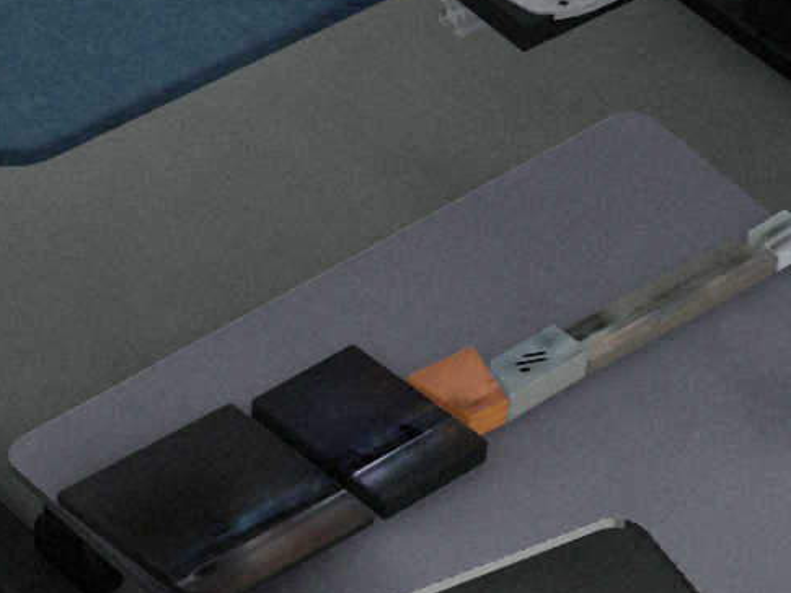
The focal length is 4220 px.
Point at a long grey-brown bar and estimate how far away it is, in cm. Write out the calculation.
Location: (700, 287)
Edge pixels: (661, 277), (685, 322)
Apparent size = √((685 − 661)² + (322 − 277)²) = 51 px
Real size ≈ 5.2 cm
Depth = focal length × real size / apparent size = 4220 × 5.2 / 51 = 430.3 cm
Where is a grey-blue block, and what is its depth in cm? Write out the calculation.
Location: (532, 380)
Edge pixels: (522, 343), (552, 395)
Apparent size = √((552 − 522)² + (395 − 343)²) = 60 px
Real size ≈ 5.6 cm
Depth = focal length × real size / apparent size = 4220 × 5.6 / 60 = 393.9 cm
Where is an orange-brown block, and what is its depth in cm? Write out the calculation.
Location: (463, 372)
Edge pixels: (438, 361), (486, 431)
Apparent size = √((486 − 438)² + (431 − 361)²) = 85 px
Real size ≈ 8.1 cm
Depth = focal length × real size / apparent size = 4220 × 8.1 / 85 = 402.1 cm
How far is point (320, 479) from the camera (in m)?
3.85
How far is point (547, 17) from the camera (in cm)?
344.6
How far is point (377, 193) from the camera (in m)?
4.46
